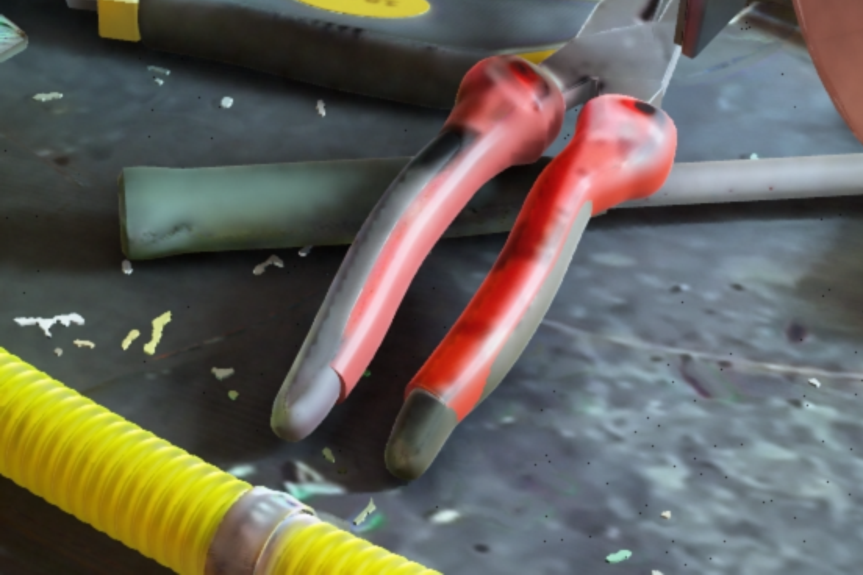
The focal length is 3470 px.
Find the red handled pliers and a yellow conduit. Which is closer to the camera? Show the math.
Red handled pliers: at (624, 60), depth: about 89.3 cm
Yellow conduit: at (179, 511), depth: about 77.1 cm
Compare the depths: 77.1 < 89.3
Closer to the camera: yellow conduit
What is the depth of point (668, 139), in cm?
87.1
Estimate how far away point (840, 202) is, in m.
0.914
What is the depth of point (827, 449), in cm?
83.4
